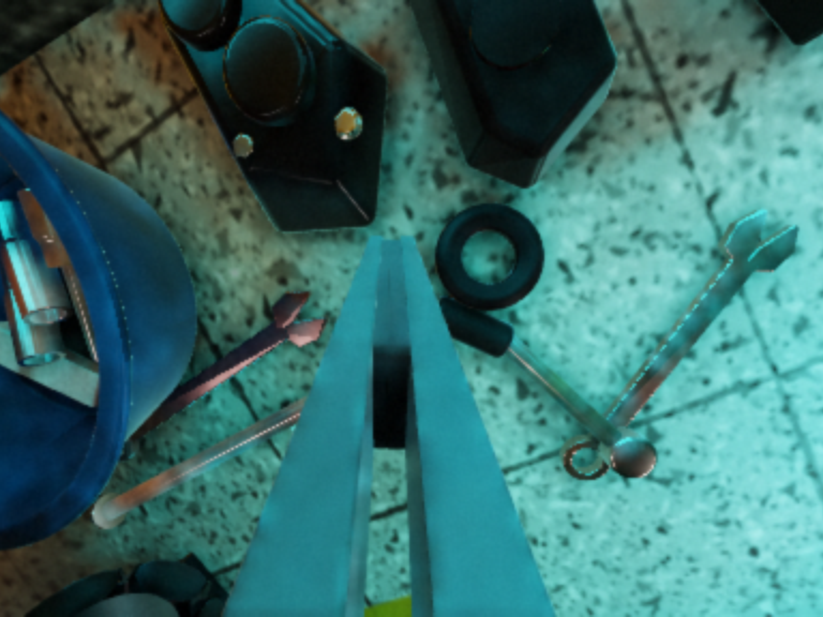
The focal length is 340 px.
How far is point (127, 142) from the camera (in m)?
0.218
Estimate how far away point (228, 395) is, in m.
0.244
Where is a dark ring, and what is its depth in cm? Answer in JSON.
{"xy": [464, 290], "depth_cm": 18.3}
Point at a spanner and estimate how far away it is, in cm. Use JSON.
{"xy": [740, 256], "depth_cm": 17.6}
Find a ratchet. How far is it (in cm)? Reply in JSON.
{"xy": [479, 326], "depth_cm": 18.7}
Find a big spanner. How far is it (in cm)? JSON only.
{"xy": [196, 388], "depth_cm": 23.9}
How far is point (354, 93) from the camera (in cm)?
15.5
